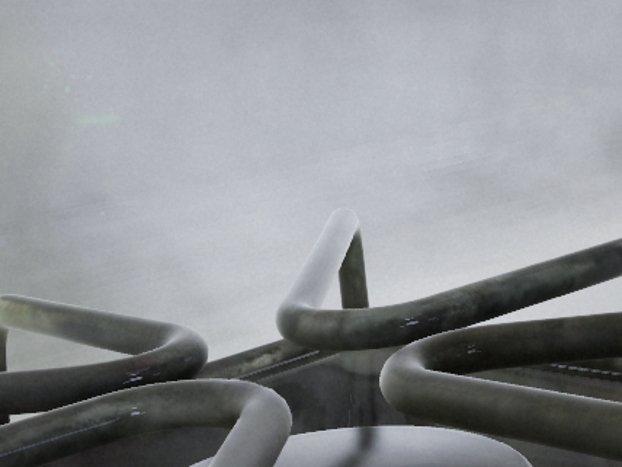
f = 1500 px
lens-to-surface at [45, 192] distance: 41.1 cm
depth at the surface at [122, 93]: 42.5 cm
farther from viewpoint the surface at [388, 205] vs the surface at [99, 377]: The surface at [388, 205]
camera depth of the surface at [183, 268]: 43.3 cm
the surface at [397, 281] compared to the surface at [433, 355], nearer: The surface at [433, 355]
distance the surface at [183, 268] to the surface at [433, 355]: 22.0 cm
